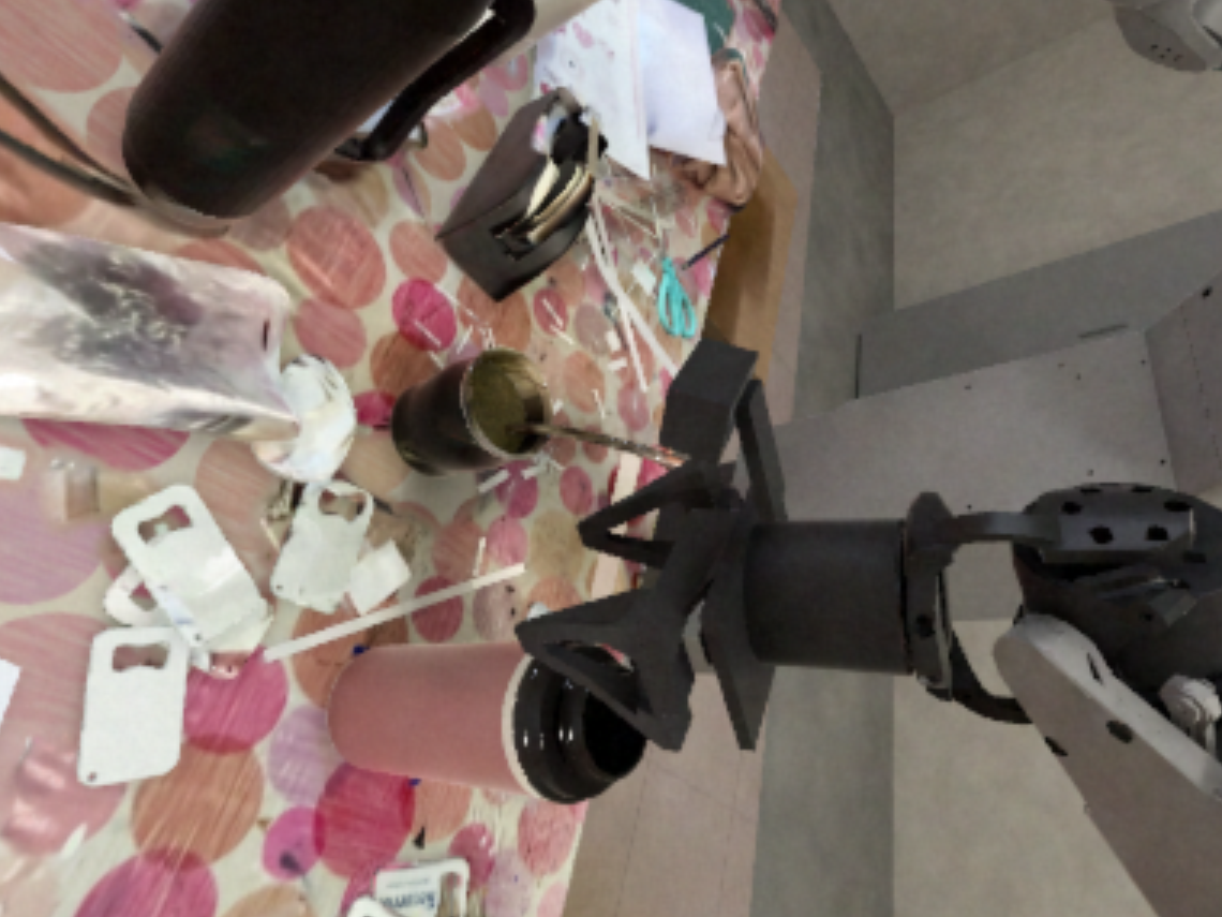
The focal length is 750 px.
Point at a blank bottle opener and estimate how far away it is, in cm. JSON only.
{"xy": [184, 580], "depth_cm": 40.9}
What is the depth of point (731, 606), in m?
0.267
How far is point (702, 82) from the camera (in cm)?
93.3
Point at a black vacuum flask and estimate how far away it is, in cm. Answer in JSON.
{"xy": [329, 30], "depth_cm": 31.8}
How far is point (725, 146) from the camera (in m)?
0.933
